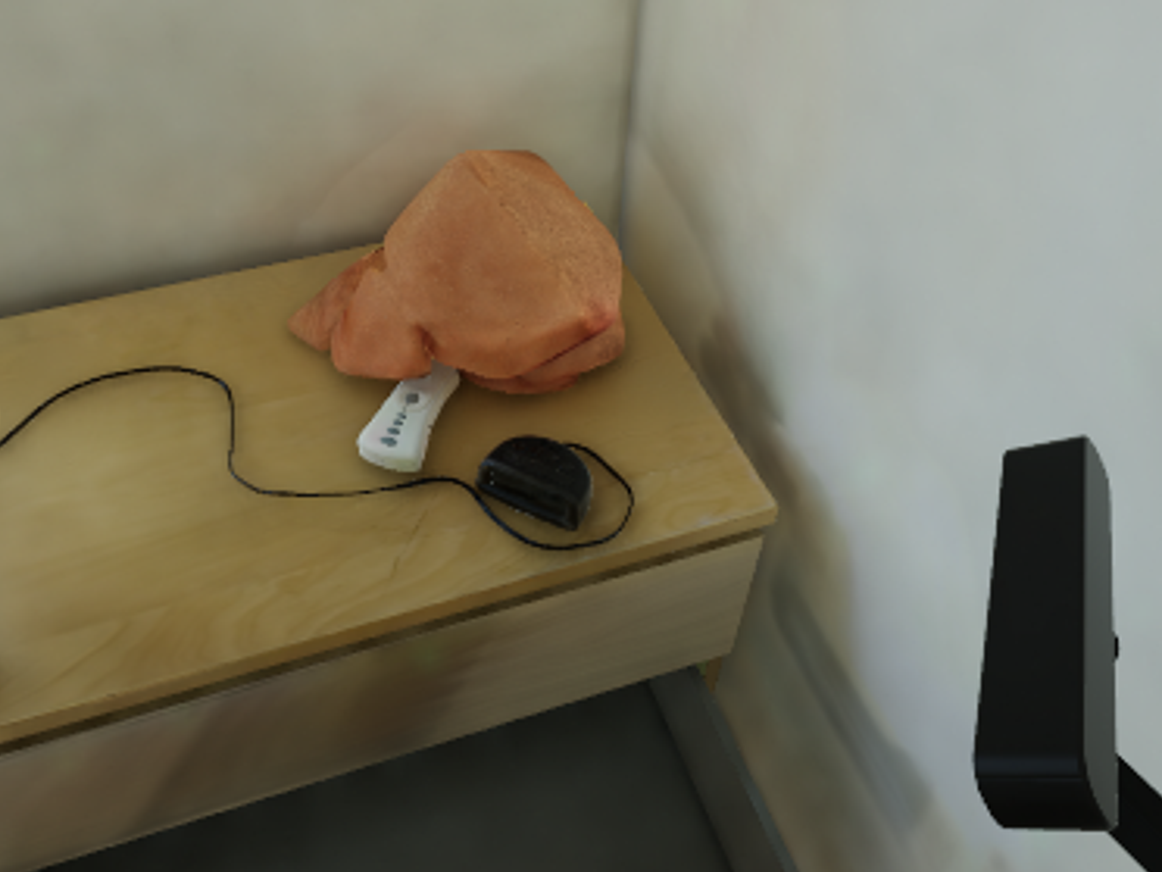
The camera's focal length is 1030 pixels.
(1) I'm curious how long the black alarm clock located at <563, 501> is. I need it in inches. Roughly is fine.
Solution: 4 inches
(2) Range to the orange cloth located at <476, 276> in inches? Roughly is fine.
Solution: 37 inches
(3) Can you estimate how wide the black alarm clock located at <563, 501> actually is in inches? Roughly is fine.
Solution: 3 inches
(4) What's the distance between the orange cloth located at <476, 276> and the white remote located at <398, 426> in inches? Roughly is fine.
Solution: 6 inches
